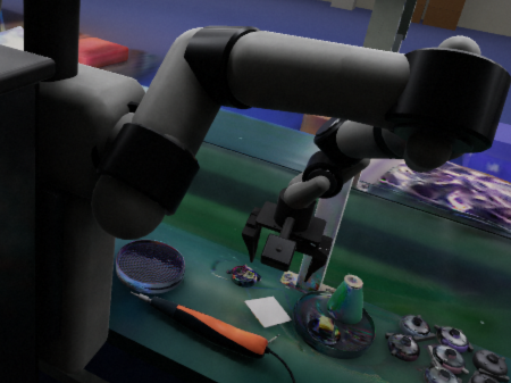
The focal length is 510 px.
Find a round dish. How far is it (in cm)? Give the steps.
Location: (167, 265)
Edge pixels: (116, 266), (184, 266)
Size in pixels = 184 - 116 = 68 px
Physical size ≈ 12.9 cm
Depth = focal length · physical size / size in pixels = 510 · 12.9 / 68 = 96.8 cm
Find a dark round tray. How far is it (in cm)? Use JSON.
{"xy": [308, 308], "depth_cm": 90.6}
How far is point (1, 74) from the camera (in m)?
0.443
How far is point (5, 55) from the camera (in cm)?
49.1
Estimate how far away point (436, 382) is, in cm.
79.3
